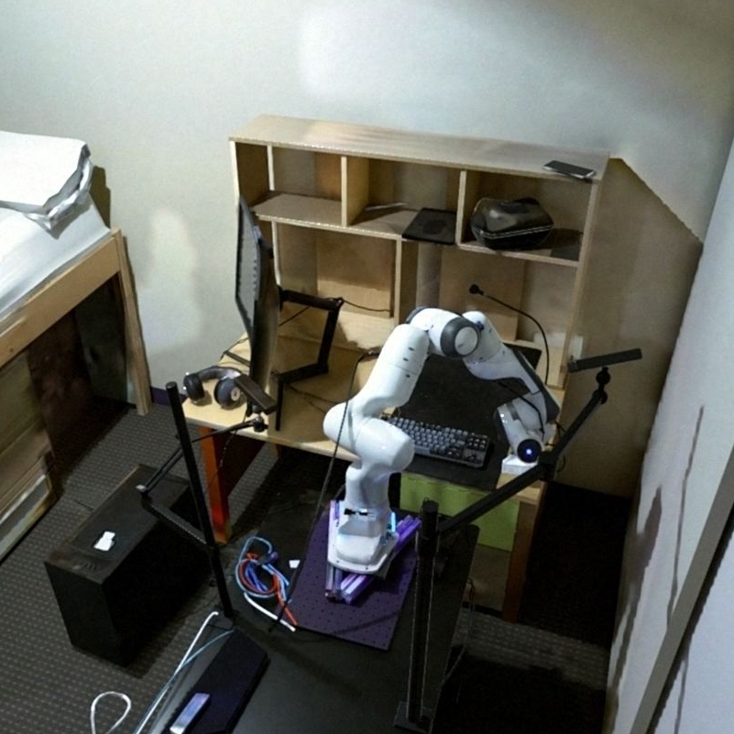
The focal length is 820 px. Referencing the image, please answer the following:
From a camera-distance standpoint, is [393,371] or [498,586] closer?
[393,371]

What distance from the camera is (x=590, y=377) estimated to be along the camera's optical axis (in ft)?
10.305

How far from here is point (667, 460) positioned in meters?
2.434

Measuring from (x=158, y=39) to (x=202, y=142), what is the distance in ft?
1.275

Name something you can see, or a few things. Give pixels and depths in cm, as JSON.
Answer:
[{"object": "black slab", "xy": [227, 667], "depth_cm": 193.4}, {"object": "black case", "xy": [527, 214], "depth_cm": 263.3}, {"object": "black monitor", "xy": [259, 280], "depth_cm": 238.4}]

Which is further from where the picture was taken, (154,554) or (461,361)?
(461,361)

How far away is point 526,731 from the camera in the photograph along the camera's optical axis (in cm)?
262.3

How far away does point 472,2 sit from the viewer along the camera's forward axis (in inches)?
101.53

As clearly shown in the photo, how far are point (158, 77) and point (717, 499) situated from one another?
97.78 inches

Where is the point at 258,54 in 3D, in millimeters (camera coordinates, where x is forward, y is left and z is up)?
(2898, 381, 1098)

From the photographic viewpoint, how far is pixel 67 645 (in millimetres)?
2851

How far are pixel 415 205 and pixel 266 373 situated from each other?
2.989 ft

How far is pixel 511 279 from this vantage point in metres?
2.971

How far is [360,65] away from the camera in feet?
9.184

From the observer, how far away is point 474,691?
8.989ft

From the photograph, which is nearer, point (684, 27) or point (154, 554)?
point (684, 27)

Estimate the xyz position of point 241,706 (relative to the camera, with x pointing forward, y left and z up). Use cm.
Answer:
(187.3, 29.2, -79.1)

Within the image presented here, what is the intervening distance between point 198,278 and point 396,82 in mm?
1247
